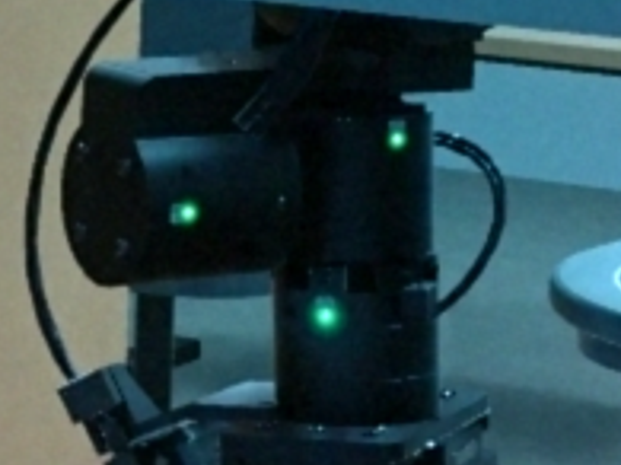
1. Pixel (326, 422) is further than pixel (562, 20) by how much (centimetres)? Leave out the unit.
47.3
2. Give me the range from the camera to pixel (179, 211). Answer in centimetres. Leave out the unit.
80.8
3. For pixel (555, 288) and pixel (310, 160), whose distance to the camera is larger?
pixel (310, 160)
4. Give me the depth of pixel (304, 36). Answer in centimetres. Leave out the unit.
82.3
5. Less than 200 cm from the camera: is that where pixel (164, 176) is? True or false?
true
